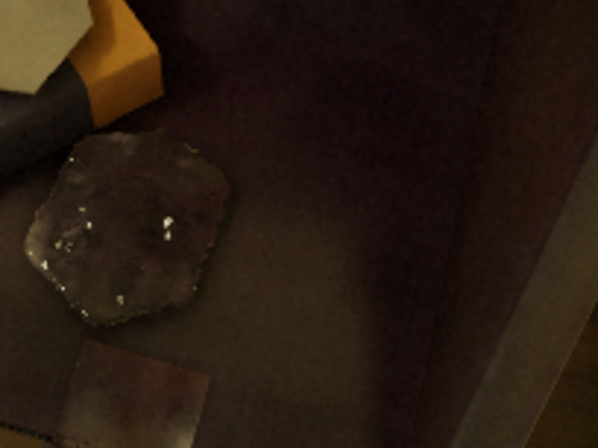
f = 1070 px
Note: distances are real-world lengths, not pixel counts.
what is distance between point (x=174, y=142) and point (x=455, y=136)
Around 103 mm.
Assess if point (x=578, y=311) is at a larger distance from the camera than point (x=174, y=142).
No.
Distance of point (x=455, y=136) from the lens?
It's 390 mm away.
